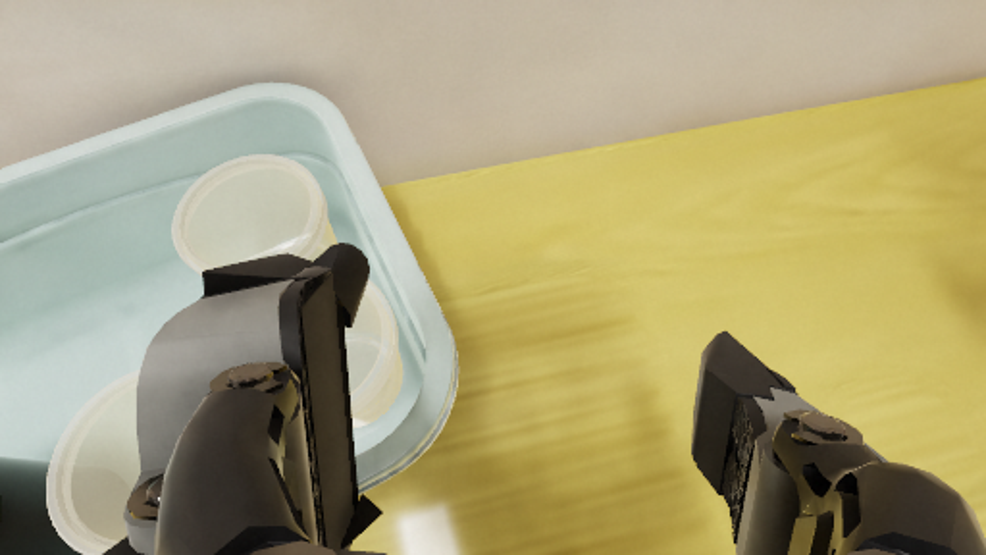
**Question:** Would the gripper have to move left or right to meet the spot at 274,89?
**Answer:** Relative to the gripper, the spot at 274,89 is on the left.

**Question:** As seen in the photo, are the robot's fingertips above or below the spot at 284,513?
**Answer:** The robot's fingertips appear above the spot at 284,513 in the photo.

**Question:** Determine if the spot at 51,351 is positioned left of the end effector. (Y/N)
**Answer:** Y

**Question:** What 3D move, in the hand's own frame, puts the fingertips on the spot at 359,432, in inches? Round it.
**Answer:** Reaching the spot at 359,432 means the fingers travel 3 in left, 3 in down and 3 in forward.

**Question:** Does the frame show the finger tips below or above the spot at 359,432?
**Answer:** The finger tips appear above the spot at 359,432 in the frame.

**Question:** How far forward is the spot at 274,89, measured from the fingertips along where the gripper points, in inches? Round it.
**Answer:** The approach depth from the fingertips to the spot at 274,89 is about 4 in.

